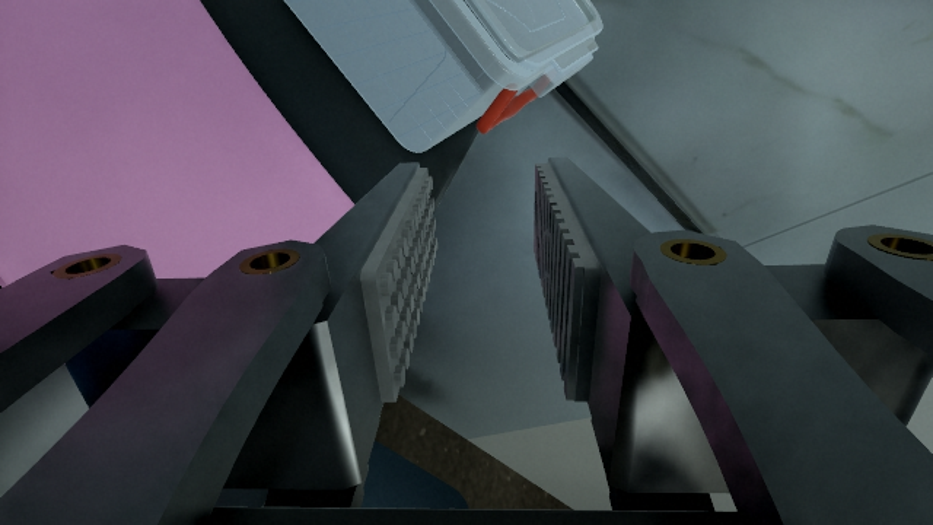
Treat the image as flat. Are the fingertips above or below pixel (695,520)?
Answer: The fingertips appear above pixel (695,520) in the image.
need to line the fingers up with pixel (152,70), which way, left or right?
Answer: Left, as far as I can tell.
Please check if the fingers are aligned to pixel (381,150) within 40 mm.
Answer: nope
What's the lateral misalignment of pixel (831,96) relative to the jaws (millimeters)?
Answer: My estimate is 293 mm right.
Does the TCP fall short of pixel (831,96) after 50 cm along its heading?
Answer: nope
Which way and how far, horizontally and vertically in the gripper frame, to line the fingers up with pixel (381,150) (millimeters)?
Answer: It's 61 mm left and 20 mm down in the gripper's frame.
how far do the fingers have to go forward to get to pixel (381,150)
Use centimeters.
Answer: Around 15.9 cm forward.
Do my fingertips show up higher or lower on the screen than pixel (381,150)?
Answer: In the 2D image, the fingertips appear lower than pixel (381,150).
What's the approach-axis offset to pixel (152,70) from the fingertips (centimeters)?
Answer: About 9.1 cm along the axis.
